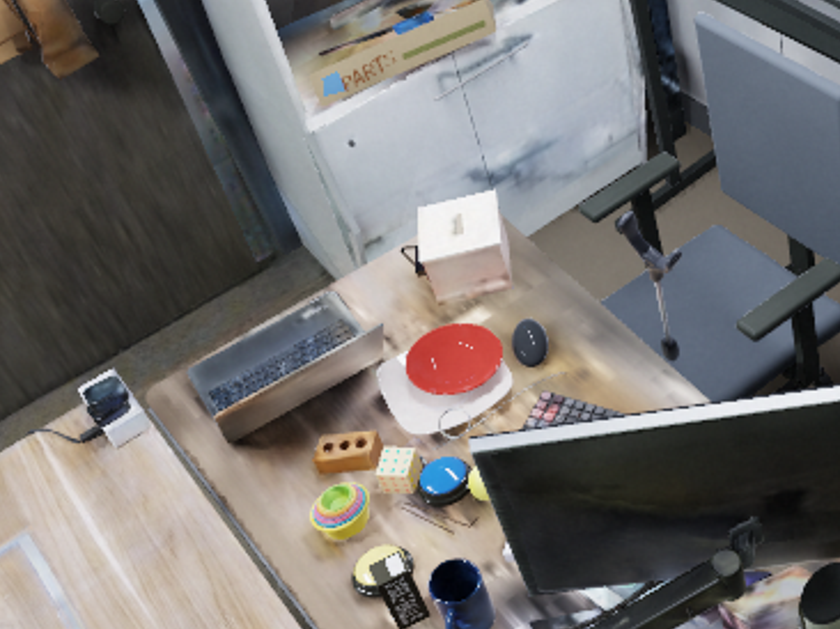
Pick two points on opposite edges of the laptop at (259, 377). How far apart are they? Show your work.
Actual span ≈ 30.6 cm
Opposite edges: (206, 407), (357, 323)
Span in pixels = sqrt((357 - 206)^2 + (407 - 323)^2) = 173 px
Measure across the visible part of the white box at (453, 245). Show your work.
Actual span ≈ 18.8 cm
Opposite edges: (443, 202), (466, 300)
Span in pixels = sqrt((466 - 443)^2 + (300 - 202)^2) = 101 px
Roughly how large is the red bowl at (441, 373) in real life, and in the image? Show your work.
Actual span ≈ 17.5 cm
Opposite edges: (406, 359), (502, 359)
Span in pixels = 502 - 406 = 96 px
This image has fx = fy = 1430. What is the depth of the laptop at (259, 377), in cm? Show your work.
Distance from the camera = focal length * actual span / span in pixels = 1430 * 30.6 / 173 = 252.9 cm
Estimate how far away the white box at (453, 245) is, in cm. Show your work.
Distance from the camera = focal length * actual span / span in pixels = 1430 * 18.8 / 101 = 266.2 cm
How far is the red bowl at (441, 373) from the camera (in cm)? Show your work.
Distance from the camera = focal length * actual span / span in pixels = 1430 * 17.5 / 96 = 260.7 cm
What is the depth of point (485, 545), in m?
2.22
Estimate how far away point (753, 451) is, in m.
1.70
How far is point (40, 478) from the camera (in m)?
2.44
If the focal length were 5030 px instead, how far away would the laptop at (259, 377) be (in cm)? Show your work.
Distance from the camera = focal length * actual span / span in pixels = 5030 * 30.6 / 173 = 889.7 cm
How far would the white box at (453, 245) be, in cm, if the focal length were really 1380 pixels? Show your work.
Distance from the camera = focal length * actual span / span in pixels = 1380 * 18.8 / 101 = 256.9 cm
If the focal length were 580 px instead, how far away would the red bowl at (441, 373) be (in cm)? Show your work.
Distance from the camera = focal length * actual span / span in pixels = 580 * 17.5 / 96 = 105.7 cm
